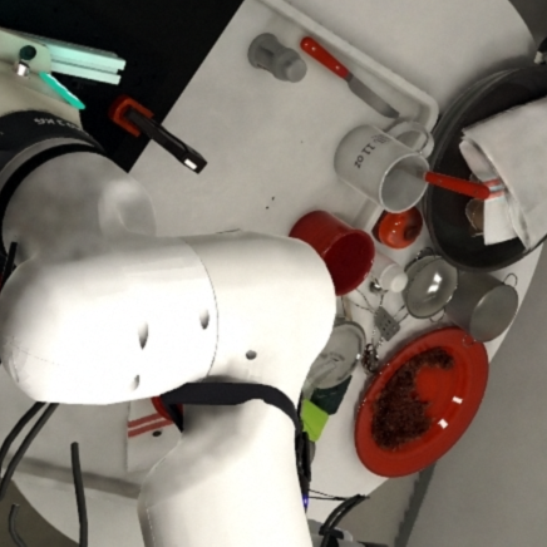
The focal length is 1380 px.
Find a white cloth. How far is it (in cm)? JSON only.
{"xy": [518, 167], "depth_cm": 189.9}
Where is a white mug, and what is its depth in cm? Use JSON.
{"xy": [361, 154], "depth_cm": 172.6}
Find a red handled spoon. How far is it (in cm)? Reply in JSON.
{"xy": [439, 180], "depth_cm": 172.7}
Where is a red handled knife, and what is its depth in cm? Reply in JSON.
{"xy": [310, 44], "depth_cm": 164.0}
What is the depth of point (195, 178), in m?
1.635
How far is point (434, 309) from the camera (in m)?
1.977
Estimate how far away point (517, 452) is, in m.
2.336
